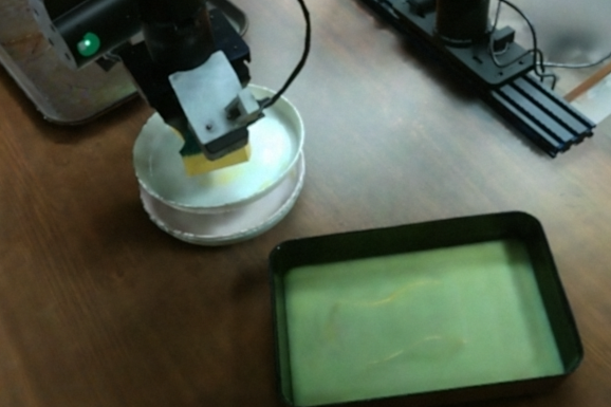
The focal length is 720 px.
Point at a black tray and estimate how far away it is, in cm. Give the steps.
Pixel: (420, 331)
Edge pixels: (272, 334), (566, 295)
Apparent span = sqrt((566 - 272)**2 + (334 - 295)**2) = 297 px
Physical span ~ 27.2 cm
Distance from the camera = focal length * physical span / apparent span = 720 * 27.2 / 297 = 65.9 cm
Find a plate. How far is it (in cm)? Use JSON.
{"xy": [265, 227], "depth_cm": 75.4}
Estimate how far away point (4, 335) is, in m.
0.730
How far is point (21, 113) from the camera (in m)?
0.915
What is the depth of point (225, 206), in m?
0.710
